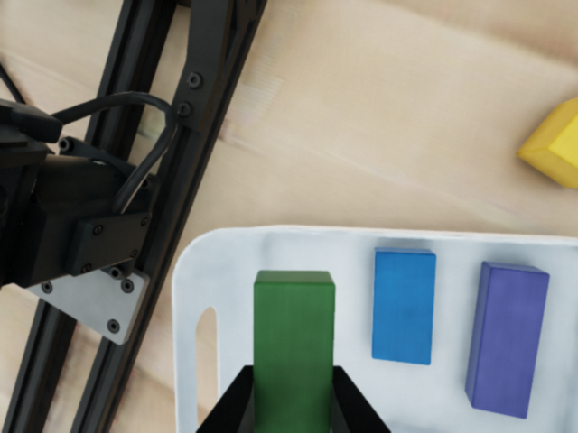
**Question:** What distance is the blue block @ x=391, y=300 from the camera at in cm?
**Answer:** 16.8 cm

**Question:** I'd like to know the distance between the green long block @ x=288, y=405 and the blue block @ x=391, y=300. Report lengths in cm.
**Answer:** 8.9 cm

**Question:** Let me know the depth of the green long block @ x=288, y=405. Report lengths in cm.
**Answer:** 10.0 cm

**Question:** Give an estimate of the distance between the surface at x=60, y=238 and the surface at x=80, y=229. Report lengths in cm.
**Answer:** 0.8 cm

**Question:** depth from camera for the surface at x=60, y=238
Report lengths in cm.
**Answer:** 12.7 cm

